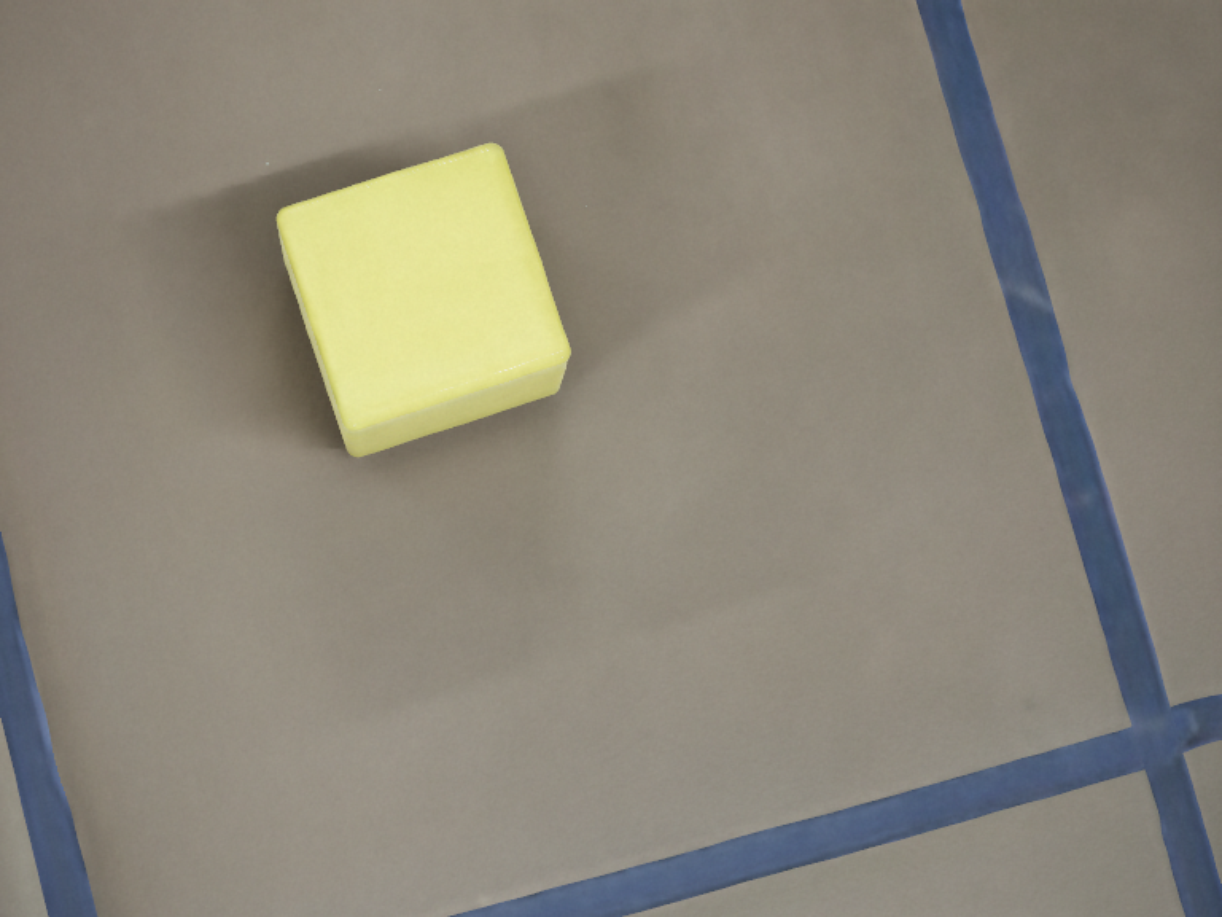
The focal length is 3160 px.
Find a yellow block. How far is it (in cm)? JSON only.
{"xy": [414, 346], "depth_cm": 65.3}
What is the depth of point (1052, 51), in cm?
72.1
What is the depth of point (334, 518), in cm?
69.7
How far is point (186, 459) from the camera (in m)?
0.697
